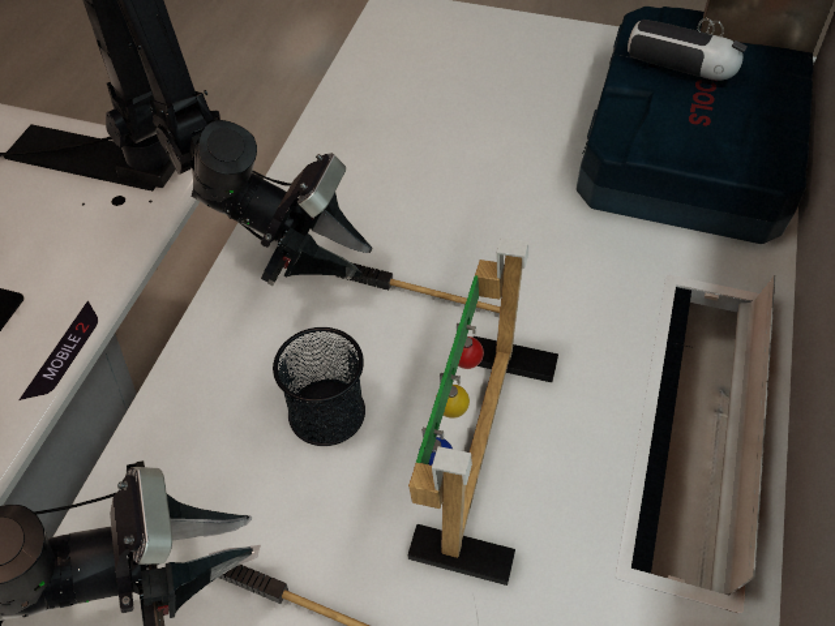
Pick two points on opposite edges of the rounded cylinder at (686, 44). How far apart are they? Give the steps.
Real span: about 14.6 cm
Edge pixels: (632, 28), (742, 61)
Apparent span = sqrt((742 - 632)^2 + (61 - 28)^2) = 115 px
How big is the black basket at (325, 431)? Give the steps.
Real span: about 12.9 cm
Edge pixels: (317, 327), (320, 445)
Apparent span = sqrt((320 - 317)^2 + (445 - 327)^2) = 118 px
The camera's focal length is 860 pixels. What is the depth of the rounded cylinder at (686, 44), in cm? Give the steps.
Distance from the camera = focal length * real span / apparent span = 860 * 14.6 / 115 = 109.2 cm
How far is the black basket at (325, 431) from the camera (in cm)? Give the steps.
Distance from the camera = focal length * real span / apparent span = 860 * 12.9 / 118 = 94.0 cm
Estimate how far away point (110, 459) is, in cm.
91.9
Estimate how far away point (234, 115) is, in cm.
241.7
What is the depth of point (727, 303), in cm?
105.2
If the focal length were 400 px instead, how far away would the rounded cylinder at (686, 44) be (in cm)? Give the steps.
Distance from the camera = focal length * real span / apparent span = 400 * 14.6 / 115 = 50.8 cm
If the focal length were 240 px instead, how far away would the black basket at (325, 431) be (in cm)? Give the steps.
Distance from the camera = focal length * real span / apparent span = 240 * 12.9 / 118 = 26.2 cm
